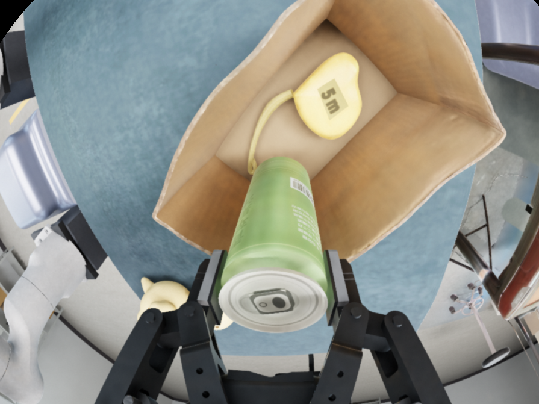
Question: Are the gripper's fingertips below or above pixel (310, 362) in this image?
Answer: above

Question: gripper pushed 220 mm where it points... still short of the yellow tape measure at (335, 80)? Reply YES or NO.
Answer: NO

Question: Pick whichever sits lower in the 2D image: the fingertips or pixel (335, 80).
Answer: the fingertips

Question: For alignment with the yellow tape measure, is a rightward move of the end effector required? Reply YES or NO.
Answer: YES

